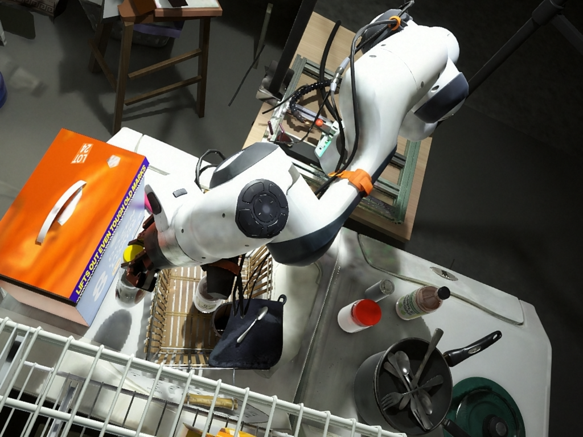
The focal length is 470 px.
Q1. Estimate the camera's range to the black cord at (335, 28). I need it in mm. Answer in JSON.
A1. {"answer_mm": 1687}

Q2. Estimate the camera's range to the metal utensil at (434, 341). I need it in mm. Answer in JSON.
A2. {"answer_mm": 1060}

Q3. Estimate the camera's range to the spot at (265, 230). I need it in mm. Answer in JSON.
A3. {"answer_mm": 518}

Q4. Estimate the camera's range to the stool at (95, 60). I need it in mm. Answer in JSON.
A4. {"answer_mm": 2169}

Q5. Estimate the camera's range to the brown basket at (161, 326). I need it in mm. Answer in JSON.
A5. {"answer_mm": 1043}

